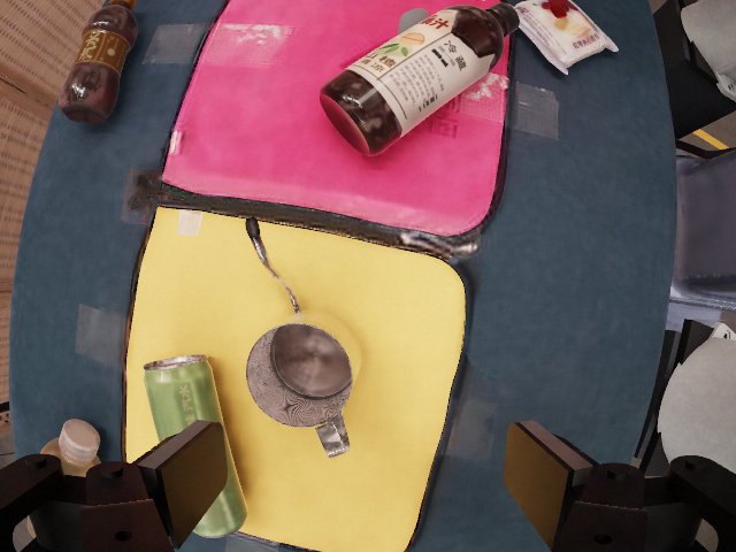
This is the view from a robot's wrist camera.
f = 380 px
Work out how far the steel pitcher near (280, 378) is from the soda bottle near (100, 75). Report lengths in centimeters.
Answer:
32.6
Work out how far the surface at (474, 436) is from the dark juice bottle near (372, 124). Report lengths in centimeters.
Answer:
25.8
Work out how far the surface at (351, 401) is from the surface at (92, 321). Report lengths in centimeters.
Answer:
25.9
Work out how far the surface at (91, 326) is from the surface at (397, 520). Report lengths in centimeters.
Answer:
33.8
